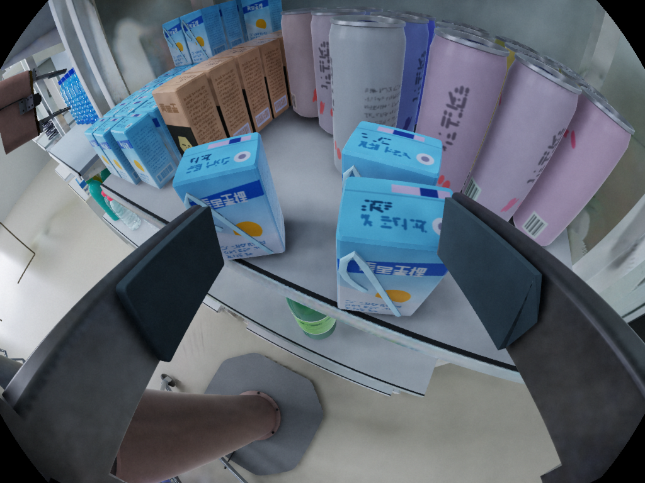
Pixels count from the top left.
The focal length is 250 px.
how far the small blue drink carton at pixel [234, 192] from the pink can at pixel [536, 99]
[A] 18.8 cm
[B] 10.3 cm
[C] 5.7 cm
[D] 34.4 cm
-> A
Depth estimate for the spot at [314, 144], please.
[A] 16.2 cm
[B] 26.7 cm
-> B
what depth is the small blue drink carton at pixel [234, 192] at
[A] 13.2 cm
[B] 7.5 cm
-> A
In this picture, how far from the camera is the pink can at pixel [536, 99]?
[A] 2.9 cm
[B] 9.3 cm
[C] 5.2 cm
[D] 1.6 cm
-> B
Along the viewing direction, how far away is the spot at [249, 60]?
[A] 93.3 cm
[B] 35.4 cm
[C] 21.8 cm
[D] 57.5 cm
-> C
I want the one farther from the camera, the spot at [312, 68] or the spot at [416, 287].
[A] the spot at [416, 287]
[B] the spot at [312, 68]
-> B
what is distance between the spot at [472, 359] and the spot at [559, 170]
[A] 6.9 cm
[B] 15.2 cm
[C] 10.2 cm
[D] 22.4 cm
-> B
